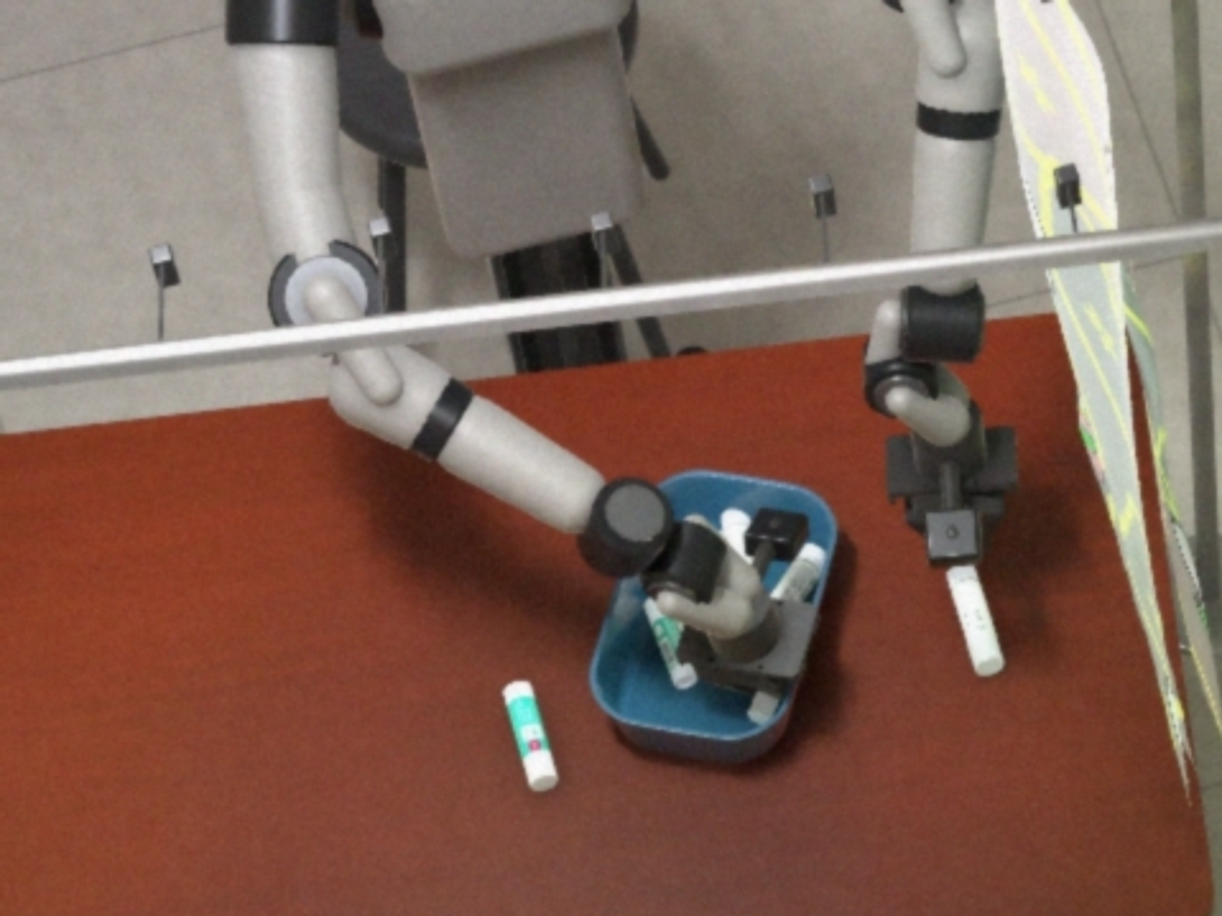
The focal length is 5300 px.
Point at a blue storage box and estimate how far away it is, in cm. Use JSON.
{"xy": [646, 697], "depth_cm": 422.3}
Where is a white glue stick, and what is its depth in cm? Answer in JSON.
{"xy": [965, 588], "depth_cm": 423.1}
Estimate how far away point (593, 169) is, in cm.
431.1
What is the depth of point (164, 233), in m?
5.459
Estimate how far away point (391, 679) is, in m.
4.257
